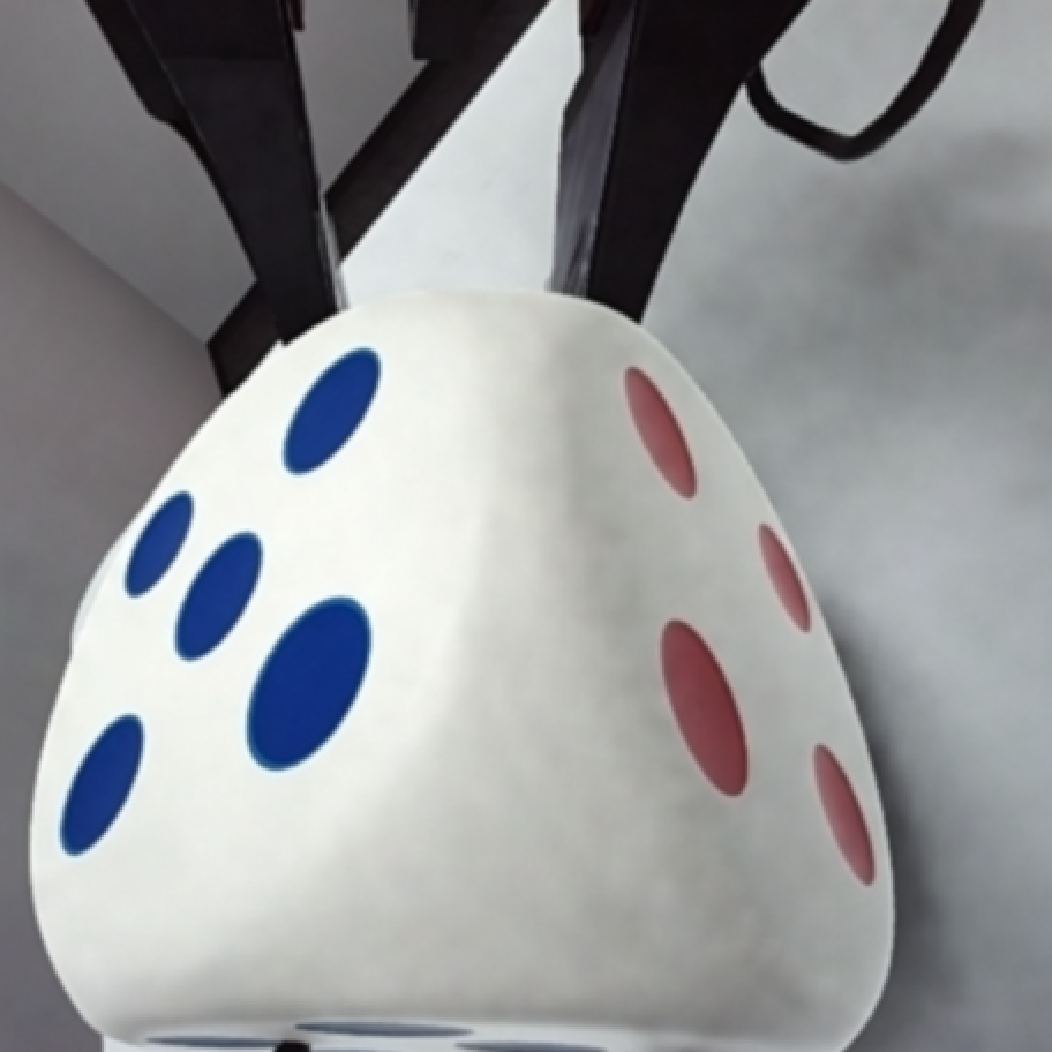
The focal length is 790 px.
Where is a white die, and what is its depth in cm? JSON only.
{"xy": [587, 852], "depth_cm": 5.3}
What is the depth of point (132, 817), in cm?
7.5
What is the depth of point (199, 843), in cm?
6.5
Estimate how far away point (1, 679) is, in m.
0.826
